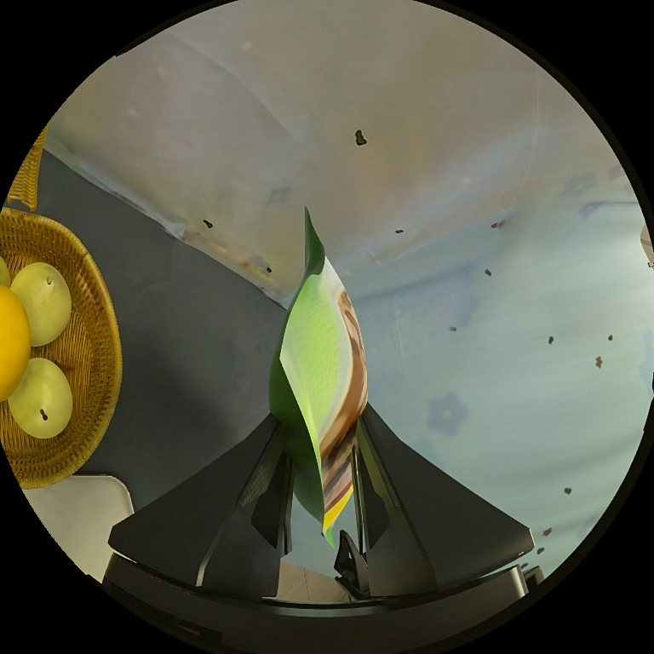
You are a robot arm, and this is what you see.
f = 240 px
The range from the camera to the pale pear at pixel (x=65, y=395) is 10.5 centimeters.
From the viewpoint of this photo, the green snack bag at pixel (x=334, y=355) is 6.1 centimeters away.
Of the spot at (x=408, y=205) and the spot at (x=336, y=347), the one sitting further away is the spot at (x=408, y=205).
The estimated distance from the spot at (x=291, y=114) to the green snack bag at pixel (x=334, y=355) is 24.2 centimeters.
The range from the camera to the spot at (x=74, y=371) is 15.1 centimeters.
